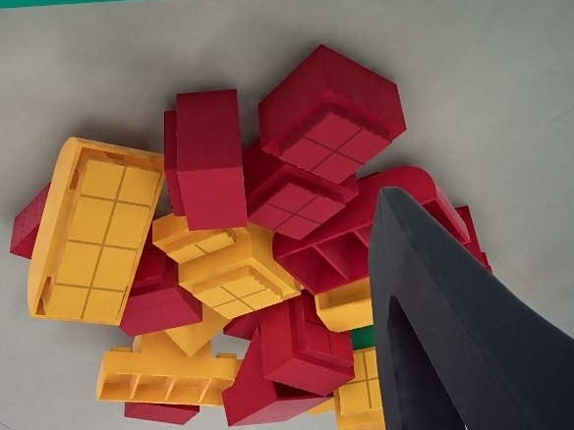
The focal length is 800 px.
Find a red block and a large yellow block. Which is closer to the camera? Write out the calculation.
Red block: pixel (189, 168), depth ≈ 23.5 cm
Large yellow block: pixel (108, 231), depth ≈ 26.2 cm
Comparison: 23.5 < 26.2
Closer: red block
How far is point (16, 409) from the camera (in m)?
0.460
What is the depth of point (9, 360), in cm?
40.7
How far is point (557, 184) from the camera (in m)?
0.303
